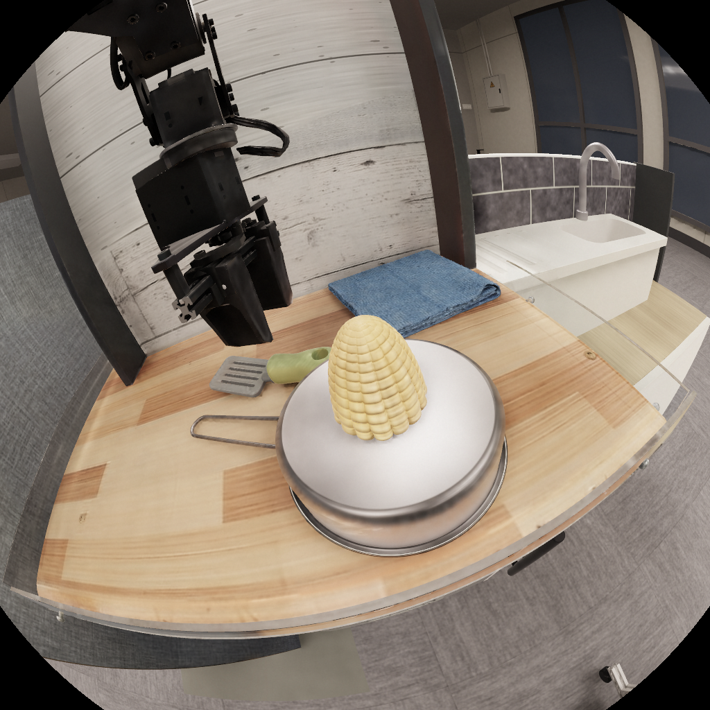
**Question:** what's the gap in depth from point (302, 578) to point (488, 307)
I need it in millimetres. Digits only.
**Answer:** 109

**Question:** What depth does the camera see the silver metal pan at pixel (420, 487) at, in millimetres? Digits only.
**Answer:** 84

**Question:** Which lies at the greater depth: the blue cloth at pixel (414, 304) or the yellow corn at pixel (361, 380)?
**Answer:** blue cloth

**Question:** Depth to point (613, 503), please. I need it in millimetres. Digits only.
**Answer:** 485

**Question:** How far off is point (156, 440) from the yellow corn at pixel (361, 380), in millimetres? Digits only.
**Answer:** 163

